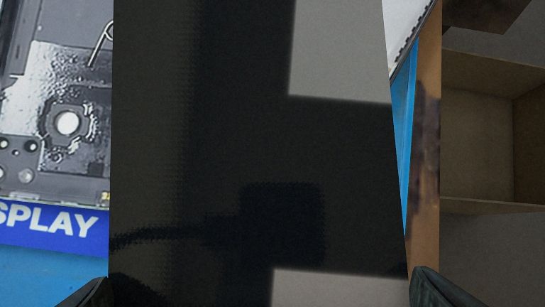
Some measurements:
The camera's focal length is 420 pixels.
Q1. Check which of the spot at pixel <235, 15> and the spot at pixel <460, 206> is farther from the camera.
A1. The spot at pixel <460, 206>.

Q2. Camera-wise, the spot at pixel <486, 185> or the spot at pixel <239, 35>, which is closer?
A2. The spot at pixel <239, 35>.

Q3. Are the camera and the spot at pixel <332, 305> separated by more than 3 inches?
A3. Yep.

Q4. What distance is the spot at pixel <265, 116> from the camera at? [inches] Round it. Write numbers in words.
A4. Four inches.

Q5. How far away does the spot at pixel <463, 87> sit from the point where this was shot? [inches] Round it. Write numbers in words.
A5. Thirty-three inches.

